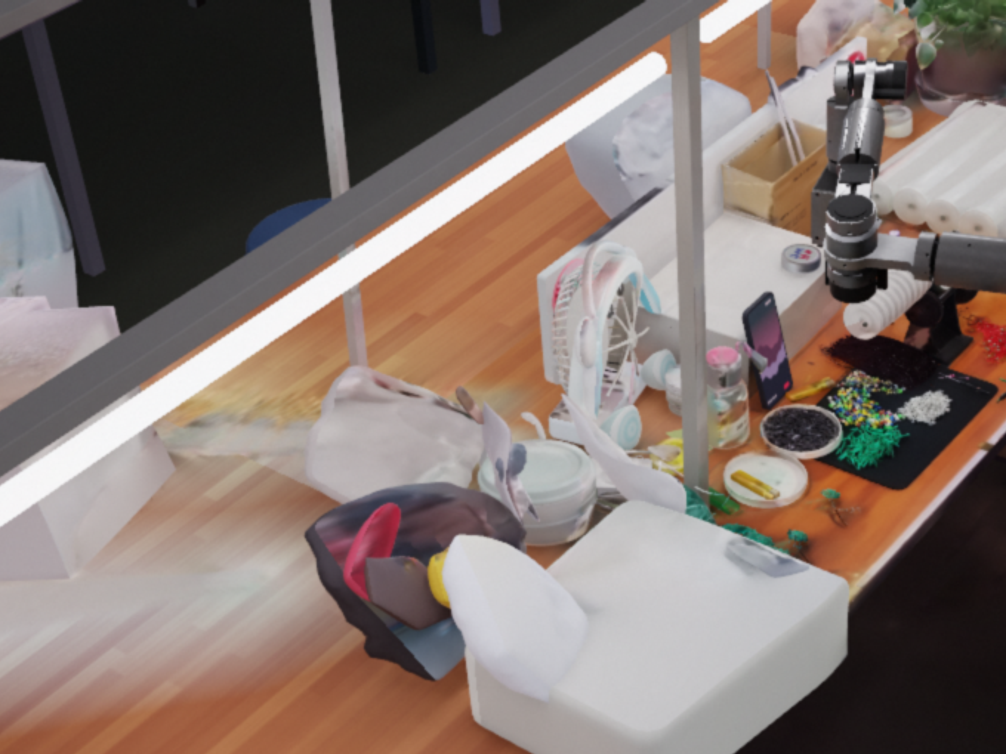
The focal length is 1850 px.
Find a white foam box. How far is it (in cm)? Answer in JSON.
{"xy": [662, 668], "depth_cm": 213.6}
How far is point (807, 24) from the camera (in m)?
3.366
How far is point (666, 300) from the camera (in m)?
2.773
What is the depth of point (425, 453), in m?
2.548
